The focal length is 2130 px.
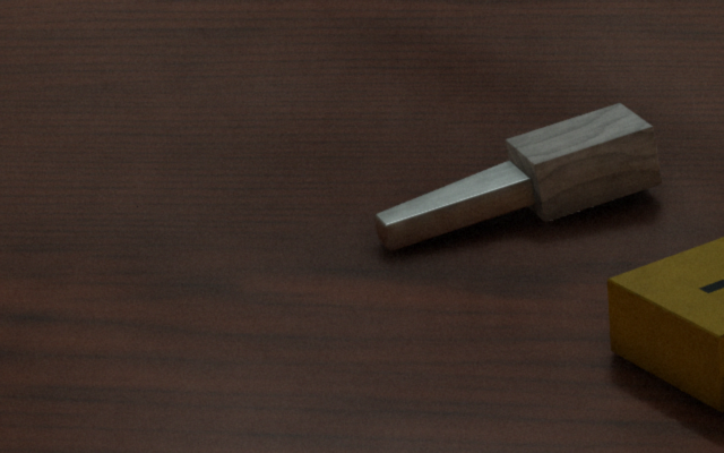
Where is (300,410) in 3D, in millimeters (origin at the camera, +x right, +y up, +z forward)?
(-10, -31, 363)

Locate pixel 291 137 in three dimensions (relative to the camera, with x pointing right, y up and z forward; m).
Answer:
(-0.016, 0.020, 0.484)

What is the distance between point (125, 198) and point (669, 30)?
15.1 cm

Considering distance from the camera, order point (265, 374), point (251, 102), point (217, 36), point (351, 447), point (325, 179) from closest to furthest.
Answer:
point (351, 447) < point (265, 374) < point (325, 179) < point (251, 102) < point (217, 36)

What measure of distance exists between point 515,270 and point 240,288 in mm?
53

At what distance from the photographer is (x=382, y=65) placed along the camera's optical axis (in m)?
0.52

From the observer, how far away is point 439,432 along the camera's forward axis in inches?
13.82

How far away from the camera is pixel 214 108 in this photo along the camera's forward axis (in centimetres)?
50.7

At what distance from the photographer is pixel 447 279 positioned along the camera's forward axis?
1.331ft

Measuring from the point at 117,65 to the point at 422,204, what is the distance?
14.8 cm

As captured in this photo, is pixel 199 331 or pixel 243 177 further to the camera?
pixel 243 177

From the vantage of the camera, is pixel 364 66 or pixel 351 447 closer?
pixel 351 447

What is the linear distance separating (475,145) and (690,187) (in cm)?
5.4

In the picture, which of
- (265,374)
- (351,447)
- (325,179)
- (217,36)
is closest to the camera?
(351,447)

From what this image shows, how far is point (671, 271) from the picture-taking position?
365 millimetres

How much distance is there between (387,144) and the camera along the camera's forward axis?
47.4 cm

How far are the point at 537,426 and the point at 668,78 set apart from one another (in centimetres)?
16.7

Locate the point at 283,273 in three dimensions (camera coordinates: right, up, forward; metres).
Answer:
(-0.015, -0.009, 0.415)

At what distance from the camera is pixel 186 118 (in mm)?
502

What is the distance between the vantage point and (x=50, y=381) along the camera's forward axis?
38.2cm

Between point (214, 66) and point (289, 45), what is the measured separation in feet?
0.07

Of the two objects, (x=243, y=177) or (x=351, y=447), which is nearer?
(x=351, y=447)

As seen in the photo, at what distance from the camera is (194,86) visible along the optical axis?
0.52 meters
